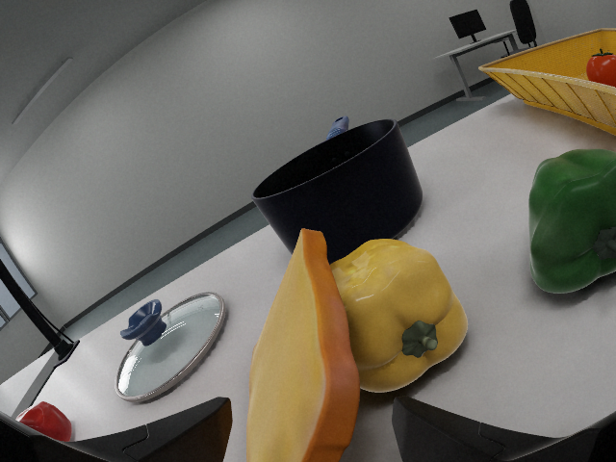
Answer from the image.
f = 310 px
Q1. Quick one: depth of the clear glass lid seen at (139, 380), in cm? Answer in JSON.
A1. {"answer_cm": 24.6}

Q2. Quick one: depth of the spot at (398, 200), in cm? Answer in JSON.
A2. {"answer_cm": 26.0}

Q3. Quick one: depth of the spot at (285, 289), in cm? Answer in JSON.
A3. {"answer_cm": 17.3}

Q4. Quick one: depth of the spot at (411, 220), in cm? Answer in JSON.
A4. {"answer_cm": 27.6}

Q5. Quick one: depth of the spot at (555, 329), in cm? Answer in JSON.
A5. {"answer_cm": 11.5}

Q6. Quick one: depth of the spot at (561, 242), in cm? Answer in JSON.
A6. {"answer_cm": 10.8}

